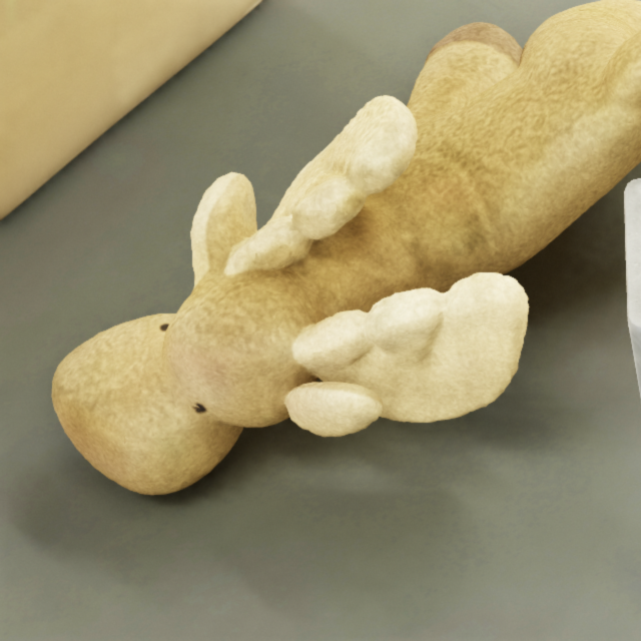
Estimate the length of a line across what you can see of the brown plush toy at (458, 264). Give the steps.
True size ≈ 7.7 cm
Endpoints: (361, 109), (518, 359)
Size in the image = √((518 - 361)² + (359 - 109)²) = 295 px
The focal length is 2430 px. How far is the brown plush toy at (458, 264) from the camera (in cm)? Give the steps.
Distance = focal length × true size / size in the image = 2430 × 7.7 / 295 = 63.4 cm
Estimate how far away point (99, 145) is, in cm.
74.8
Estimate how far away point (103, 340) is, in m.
0.628
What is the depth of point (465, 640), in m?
0.590
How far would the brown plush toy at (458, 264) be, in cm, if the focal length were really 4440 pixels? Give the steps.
Distance = focal length × true size / size in the image = 4440 × 7.7 / 295 = 115.9 cm
